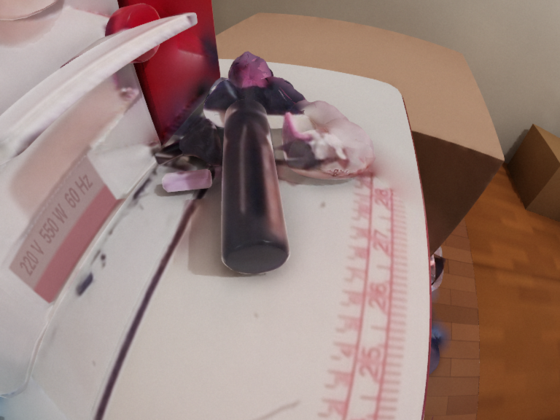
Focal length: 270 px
Question: Tell me the distance from the viewpoint to the small pale pink block at pixel x=179, y=183. Measure in mm. Answer in a sentence.
Answer: The distance from the camera to the small pale pink block at pixel x=179, y=183 is 116 millimeters.

Question: I'd like the distance from the camera to the point at x=34, y=316. Measure in mm. Answer in a sentence.
Answer: From the viewpoint of this photo, the point at x=34, y=316 is 68 millimeters away.

Question: Estimate the distance that separates the point at x=191, y=195 and the small pale pink block at pixel x=179, y=183. Measure in mm. Answer in a sentence.
Answer: Going straight from the point at x=191, y=195 to the small pale pink block at pixel x=179, y=183 covers 9 millimeters.

